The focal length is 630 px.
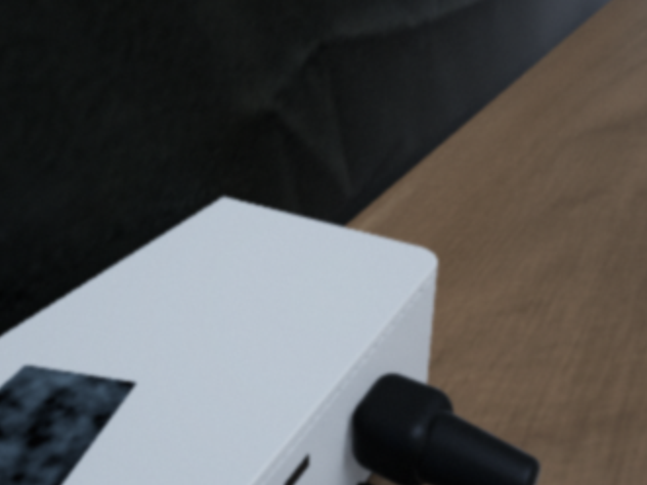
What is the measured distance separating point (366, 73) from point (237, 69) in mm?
91

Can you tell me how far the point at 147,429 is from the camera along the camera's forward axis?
112mm

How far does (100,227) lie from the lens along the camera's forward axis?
0.518ft

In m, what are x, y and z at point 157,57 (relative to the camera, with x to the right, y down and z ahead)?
(-0.043, -0.048, 0.157)

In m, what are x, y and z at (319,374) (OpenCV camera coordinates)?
(-0.001, 0.026, 0.126)

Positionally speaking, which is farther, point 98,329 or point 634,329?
point 634,329

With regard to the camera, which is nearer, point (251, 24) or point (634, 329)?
point (251, 24)

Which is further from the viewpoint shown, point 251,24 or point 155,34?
point 251,24

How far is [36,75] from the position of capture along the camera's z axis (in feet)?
0.417

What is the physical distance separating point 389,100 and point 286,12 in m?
0.104

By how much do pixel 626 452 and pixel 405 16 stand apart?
0.637 ft

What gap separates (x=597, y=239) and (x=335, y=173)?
10.6 centimetres

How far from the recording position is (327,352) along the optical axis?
0.433 ft

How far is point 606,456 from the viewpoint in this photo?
0.169 meters

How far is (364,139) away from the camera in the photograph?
0.285m

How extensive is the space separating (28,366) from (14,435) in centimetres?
2.0

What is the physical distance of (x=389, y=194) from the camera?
0.303m

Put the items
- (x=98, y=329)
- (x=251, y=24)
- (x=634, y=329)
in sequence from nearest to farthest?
(x=98, y=329) → (x=251, y=24) → (x=634, y=329)

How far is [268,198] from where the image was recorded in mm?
228

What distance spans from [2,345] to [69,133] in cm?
5.1

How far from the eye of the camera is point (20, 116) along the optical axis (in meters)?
0.127

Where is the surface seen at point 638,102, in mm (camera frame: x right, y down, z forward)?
(186, -85, 408)

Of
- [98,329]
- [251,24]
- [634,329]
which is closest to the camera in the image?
[98,329]
